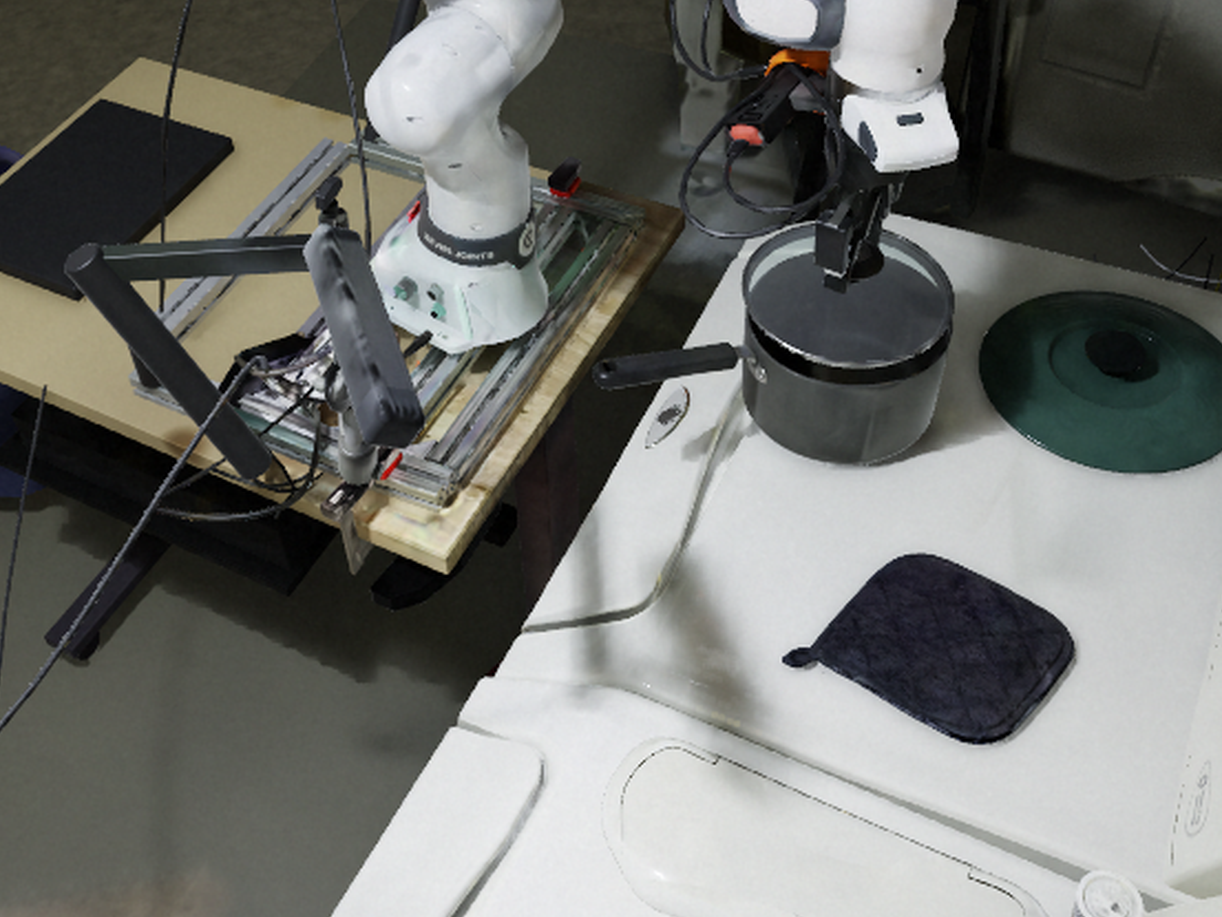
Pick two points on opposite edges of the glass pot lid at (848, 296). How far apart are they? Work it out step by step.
True size ≈ 18.8 cm
Edges: (742, 290), (954, 303)
Apparent size = sqrt((954 - 742)^2 + (303 - 290)^2) = 212 px
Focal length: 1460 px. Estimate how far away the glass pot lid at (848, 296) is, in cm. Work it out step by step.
Depth = focal length * true size / apparent size = 1460 * 18.8 / 212 = 129.5 cm
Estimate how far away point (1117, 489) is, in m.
1.339
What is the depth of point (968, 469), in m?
1.370
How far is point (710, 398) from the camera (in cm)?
150.4
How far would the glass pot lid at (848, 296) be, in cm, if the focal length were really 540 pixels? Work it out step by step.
Depth = focal length * true size / apparent size = 540 * 18.8 / 212 = 47.9 cm
